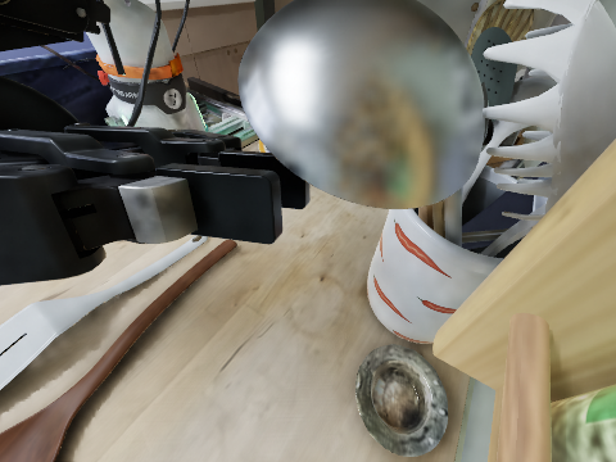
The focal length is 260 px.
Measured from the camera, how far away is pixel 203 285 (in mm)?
359

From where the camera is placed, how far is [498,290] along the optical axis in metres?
0.07

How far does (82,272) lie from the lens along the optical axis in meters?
0.07

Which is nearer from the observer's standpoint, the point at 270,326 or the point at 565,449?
the point at 565,449

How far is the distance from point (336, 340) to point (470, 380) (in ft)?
0.52

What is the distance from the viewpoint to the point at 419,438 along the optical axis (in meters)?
0.22

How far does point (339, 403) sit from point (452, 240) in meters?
0.20

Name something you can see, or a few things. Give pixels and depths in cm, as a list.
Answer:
- reddish-brown spoon (19, 444): 25.1 cm
- white pasta server (581, 95): 6.9 cm
- small round mottled dish (399, 407): 25.6 cm

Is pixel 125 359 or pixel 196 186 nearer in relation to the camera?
pixel 196 186

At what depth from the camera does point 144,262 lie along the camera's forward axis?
0.39m

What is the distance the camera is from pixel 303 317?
1.067 feet

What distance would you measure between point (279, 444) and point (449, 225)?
25.0 centimetres

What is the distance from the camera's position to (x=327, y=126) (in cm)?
7.1

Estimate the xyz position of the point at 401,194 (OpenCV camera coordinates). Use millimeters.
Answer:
(30, -11, 77)

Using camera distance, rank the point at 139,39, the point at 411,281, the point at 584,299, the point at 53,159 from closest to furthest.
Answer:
the point at 584,299
the point at 53,159
the point at 411,281
the point at 139,39

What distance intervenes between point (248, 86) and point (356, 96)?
0.04m

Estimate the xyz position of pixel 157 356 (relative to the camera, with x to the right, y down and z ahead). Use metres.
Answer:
(-0.159, 0.136, 0.301)

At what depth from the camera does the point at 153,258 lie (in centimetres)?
38.9
